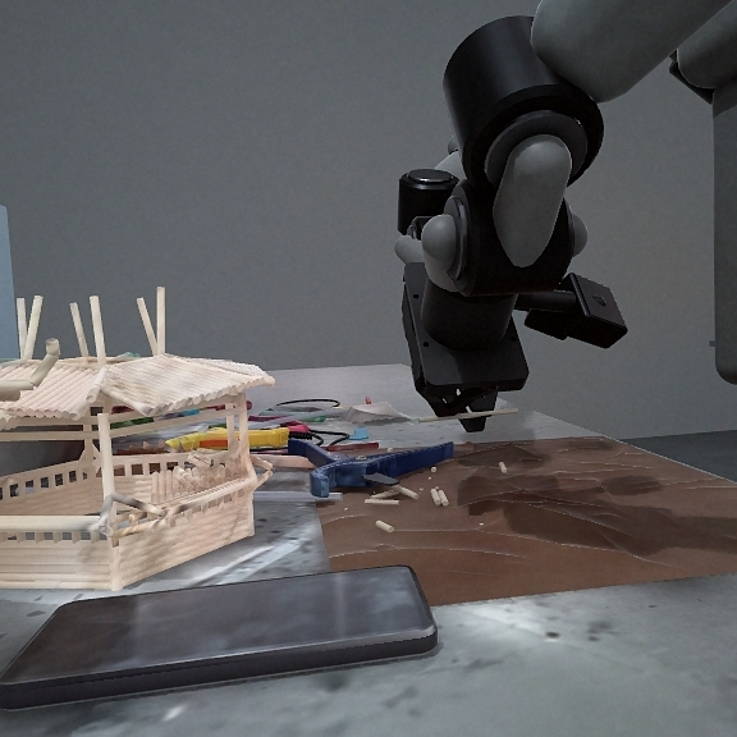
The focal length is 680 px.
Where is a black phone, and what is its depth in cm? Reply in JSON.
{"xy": [145, 658], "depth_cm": 26.3}
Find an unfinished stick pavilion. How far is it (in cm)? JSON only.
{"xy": [206, 385], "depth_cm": 39.6}
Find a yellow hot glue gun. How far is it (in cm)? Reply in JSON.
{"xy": [273, 440], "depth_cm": 75.0}
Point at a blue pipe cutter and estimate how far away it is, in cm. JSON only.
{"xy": [366, 466], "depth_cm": 54.4}
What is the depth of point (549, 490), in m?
0.526
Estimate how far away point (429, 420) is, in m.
0.525
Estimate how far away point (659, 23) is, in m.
0.256
